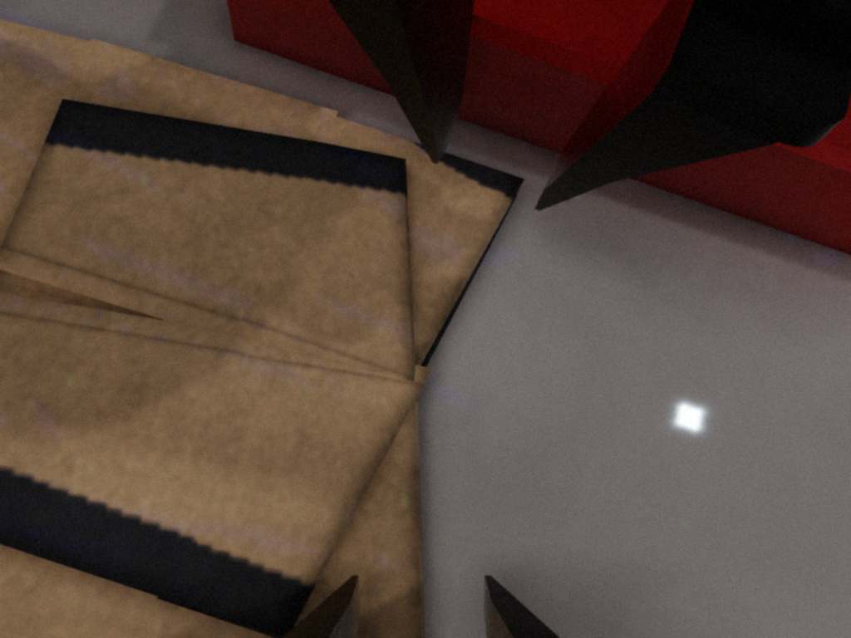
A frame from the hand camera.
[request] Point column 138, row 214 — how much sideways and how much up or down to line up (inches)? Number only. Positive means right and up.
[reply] (-3.3, 3.5)
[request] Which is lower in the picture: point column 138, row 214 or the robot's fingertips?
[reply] The robot's fingertips
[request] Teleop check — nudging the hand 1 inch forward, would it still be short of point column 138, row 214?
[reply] Yes
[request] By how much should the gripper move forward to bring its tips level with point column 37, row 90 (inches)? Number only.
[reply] 2.8
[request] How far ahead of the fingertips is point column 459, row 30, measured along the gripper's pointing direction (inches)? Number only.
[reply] 1.4
